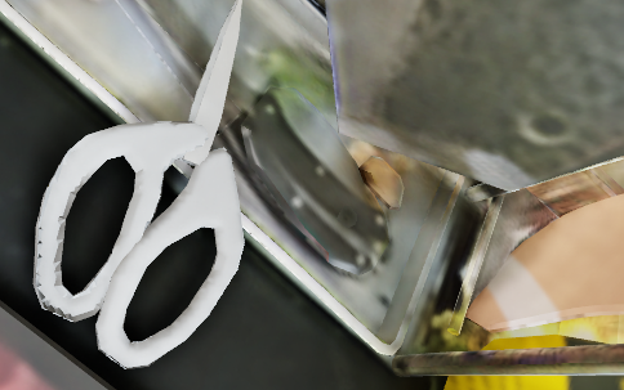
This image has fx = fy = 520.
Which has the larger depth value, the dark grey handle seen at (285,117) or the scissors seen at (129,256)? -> The dark grey handle.
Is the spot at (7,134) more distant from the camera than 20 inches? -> No.
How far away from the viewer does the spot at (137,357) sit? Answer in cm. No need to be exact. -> The spot at (137,357) sits about 22 centimeters away.
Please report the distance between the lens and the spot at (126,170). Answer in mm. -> Around 243 millimeters.
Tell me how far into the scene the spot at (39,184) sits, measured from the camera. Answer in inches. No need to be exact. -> I'd estimate 9 inches.
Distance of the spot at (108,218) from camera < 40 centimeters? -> Yes.
